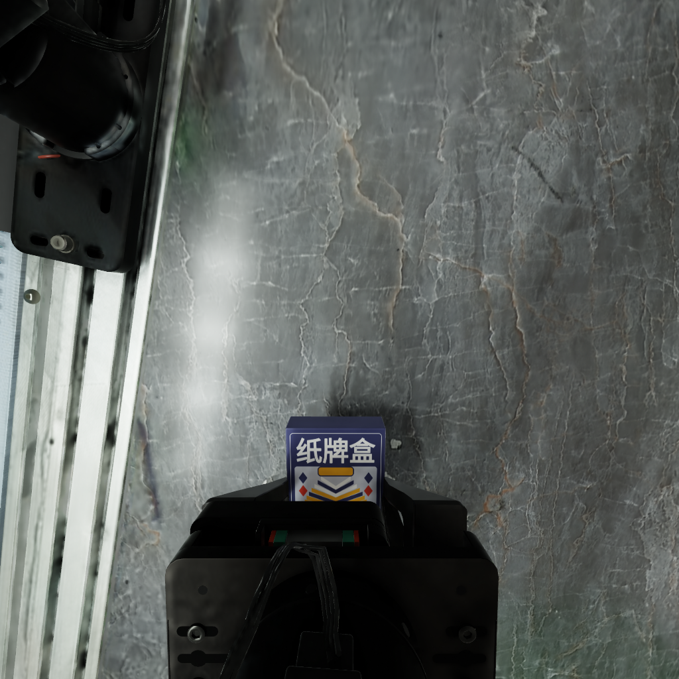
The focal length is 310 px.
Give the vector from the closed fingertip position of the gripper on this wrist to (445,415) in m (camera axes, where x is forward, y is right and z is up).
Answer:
(0.047, 0.086, 0.035)

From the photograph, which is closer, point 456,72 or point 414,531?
point 414,531

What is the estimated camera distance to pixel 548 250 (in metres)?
0.23

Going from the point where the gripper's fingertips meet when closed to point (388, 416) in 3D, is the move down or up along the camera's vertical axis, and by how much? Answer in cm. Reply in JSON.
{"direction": "up", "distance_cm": 3.4}

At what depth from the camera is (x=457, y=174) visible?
0.22m

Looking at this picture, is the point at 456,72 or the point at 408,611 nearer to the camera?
the point at 408,611

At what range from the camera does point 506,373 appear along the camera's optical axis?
24.0cm

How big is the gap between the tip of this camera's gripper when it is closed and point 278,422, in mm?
72

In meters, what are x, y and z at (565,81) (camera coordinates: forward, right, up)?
(0.213, 0.155, 0.177)

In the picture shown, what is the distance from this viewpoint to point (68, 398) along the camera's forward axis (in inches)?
9.35

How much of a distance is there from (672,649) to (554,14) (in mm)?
522

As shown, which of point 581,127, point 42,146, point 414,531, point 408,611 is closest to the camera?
point 408,611

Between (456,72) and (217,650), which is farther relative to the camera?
(456,72)

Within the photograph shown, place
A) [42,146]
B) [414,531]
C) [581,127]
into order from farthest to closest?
[581,127] > [42,146] > [414,531]

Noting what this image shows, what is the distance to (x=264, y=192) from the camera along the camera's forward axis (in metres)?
0.22

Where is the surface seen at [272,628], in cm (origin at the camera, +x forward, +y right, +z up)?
(8.1, -1.7, -7.5)

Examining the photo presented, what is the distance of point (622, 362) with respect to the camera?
0.24 metres

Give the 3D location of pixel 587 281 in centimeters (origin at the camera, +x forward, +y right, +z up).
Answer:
(23.1, 18.5, 4.3)

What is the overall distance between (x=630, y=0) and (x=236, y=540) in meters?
0.39

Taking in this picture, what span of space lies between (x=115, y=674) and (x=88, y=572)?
0.340 feet

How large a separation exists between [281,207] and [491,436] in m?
0.24

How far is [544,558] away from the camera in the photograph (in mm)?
262

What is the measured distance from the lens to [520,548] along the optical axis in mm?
260

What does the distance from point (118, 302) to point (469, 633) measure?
0.883ft

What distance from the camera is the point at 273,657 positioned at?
72 mm

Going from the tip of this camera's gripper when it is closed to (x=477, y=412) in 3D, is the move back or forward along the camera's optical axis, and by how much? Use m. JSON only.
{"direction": "forward", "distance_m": 0.047}

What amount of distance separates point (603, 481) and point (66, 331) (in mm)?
436
